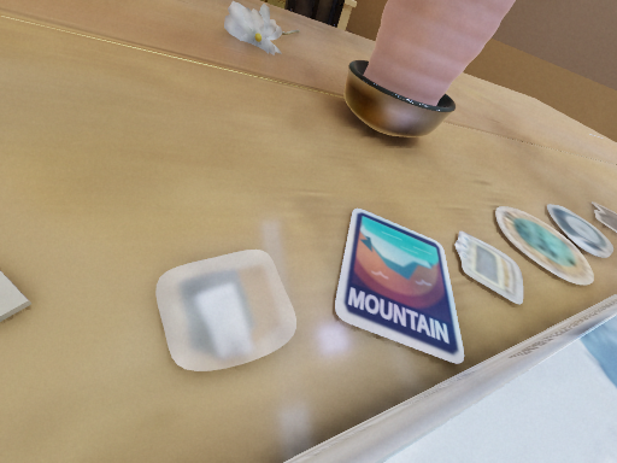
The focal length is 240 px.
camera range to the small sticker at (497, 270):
0.122 m
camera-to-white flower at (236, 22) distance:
0.251 m
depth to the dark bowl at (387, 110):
0.171 m
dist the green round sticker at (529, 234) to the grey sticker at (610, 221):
0.143 m
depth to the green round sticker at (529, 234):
0.157 m
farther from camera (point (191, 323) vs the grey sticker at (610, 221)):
the grey sticker at (610, 221)
